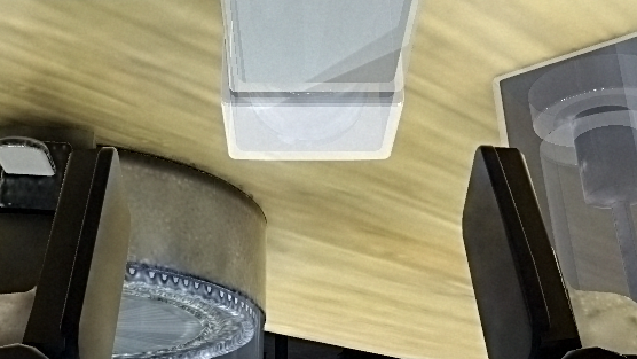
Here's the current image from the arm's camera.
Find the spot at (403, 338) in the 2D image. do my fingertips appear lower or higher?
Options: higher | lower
higher
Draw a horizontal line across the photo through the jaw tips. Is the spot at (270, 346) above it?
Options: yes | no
no
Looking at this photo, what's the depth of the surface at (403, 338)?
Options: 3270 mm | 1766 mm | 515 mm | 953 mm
515 mm
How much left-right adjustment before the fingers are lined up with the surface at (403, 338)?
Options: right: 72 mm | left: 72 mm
right: 72 mm
